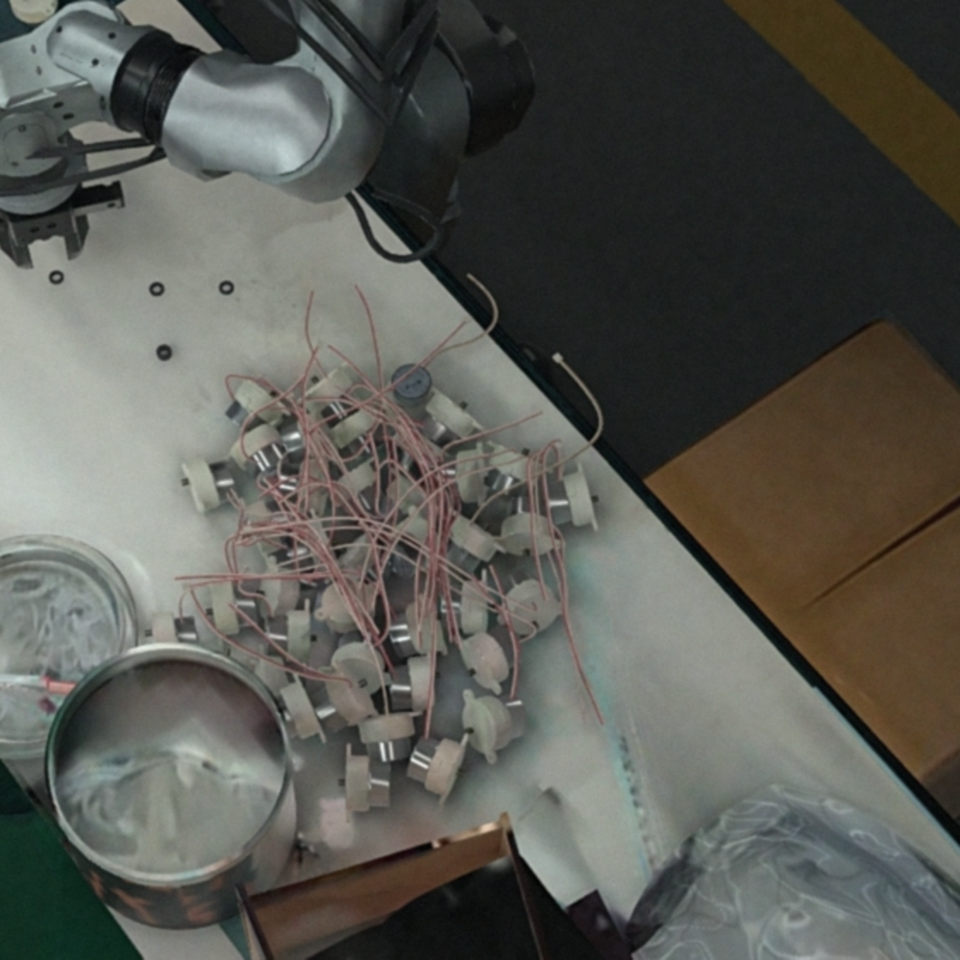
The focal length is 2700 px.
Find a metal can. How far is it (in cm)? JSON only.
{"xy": [151, 768], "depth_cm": 146.2}
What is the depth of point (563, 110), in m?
2.594
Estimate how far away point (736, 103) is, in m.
2.589
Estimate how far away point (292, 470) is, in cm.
159.1
